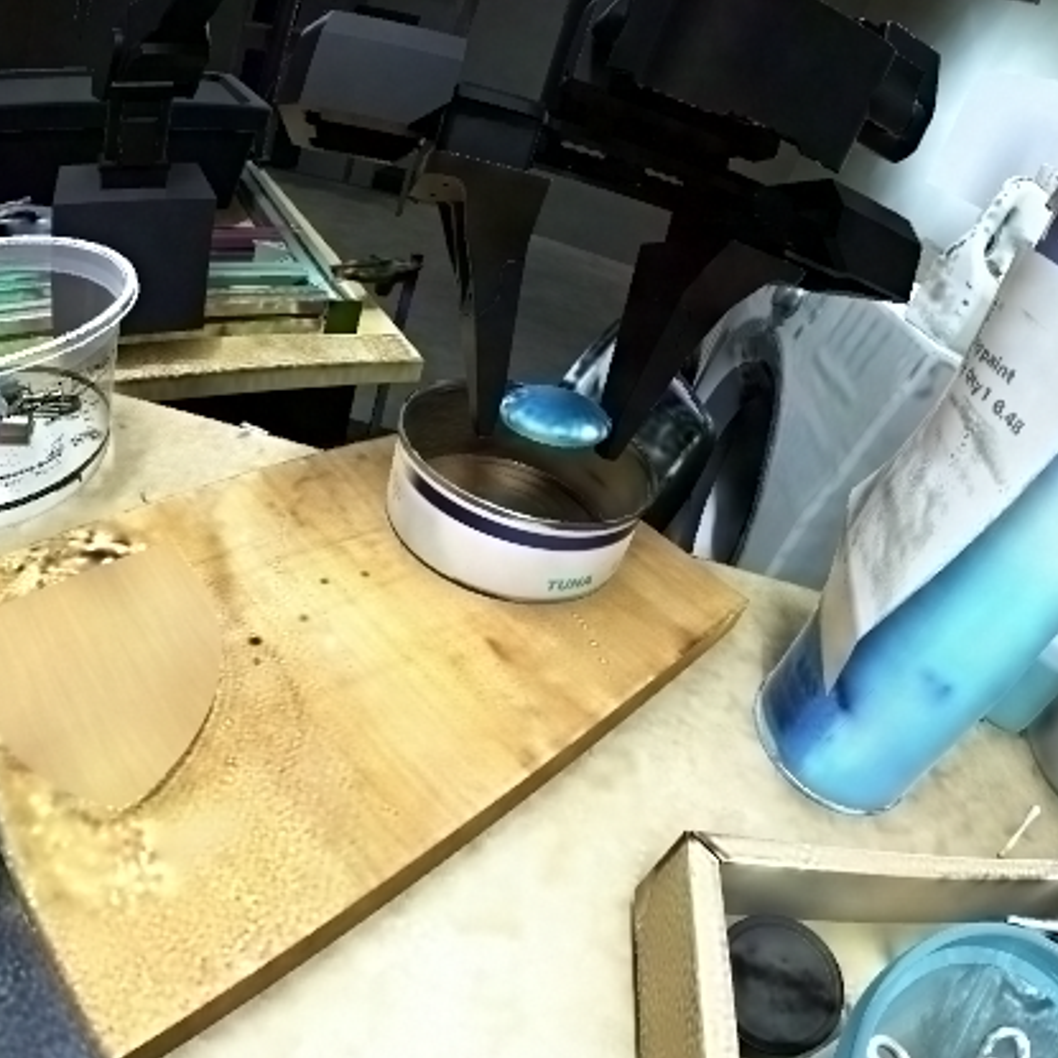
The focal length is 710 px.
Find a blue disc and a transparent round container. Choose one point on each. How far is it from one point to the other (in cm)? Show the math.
Blue disc: at (557, 414), depth ~ 18.7 cm
Transparent round container: at (3, 396), depth ~ 15.2 cm
Difference across the image ~ 15.9 cm
Depth difference = 18.7 - 15.2 = 3.5 cm
Straight-line distance = sqrt(difference across the image**2 + depth difference**2) = sqrt(15.9**2 + 3.5**2) = 16.3 cm
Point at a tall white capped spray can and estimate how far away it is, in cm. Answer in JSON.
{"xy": [942, 529], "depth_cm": 16.0}
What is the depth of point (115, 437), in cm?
23.4
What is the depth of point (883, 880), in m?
0.16
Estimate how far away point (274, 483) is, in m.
0.22
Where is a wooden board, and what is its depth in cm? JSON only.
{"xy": [31, 783], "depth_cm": 11.7}
